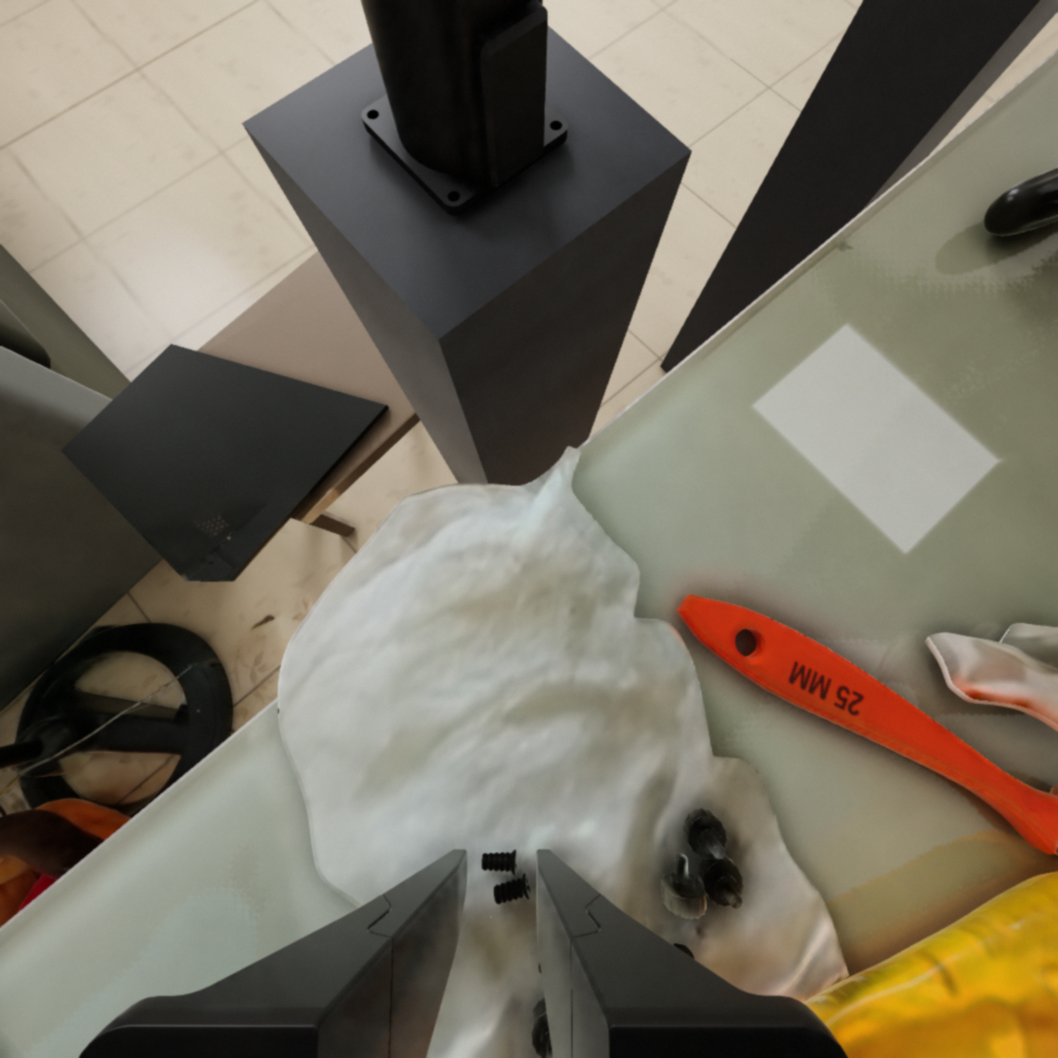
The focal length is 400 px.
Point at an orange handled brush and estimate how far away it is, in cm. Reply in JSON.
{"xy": [820, 680], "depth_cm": 12.5}
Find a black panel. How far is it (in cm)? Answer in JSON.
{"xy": [227, 459], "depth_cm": 52.6}
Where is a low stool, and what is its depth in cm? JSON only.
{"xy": [314, 313], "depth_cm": 57.6}
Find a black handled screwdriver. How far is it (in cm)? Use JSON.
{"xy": [1024, 213], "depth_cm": 14.7}
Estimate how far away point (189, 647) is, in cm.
89.0
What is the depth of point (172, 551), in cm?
50.4
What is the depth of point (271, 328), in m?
0.572
